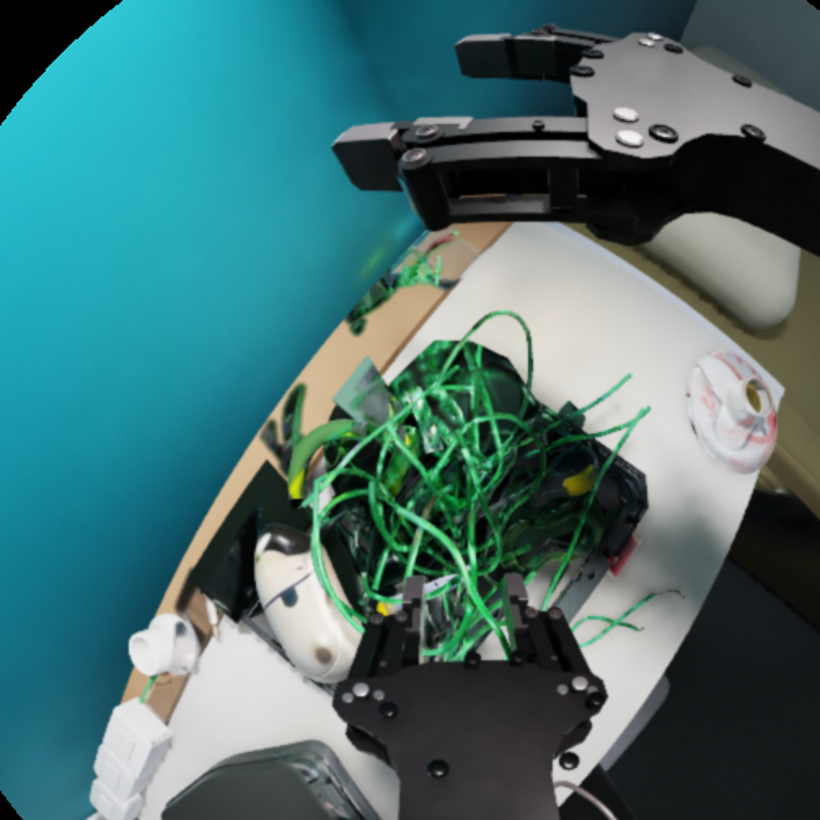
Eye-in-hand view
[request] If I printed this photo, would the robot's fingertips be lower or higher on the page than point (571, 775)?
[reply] The robot's fingertips are higher in the photo.
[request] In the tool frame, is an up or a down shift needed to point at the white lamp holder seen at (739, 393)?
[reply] Shift up.
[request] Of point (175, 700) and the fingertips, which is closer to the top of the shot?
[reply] The fingertips are nearer the top of the shot than point (175, 700).
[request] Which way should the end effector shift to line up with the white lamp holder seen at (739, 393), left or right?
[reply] Easy: right.
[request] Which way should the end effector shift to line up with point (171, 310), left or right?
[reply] Easy: left.
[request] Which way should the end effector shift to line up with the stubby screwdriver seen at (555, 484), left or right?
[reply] Easy: right.
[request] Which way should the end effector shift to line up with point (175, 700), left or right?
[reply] Easy: left.
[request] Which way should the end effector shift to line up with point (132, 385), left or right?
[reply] Easy: left.
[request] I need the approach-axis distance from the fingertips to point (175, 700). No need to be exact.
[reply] That'd be 2 centimetres.
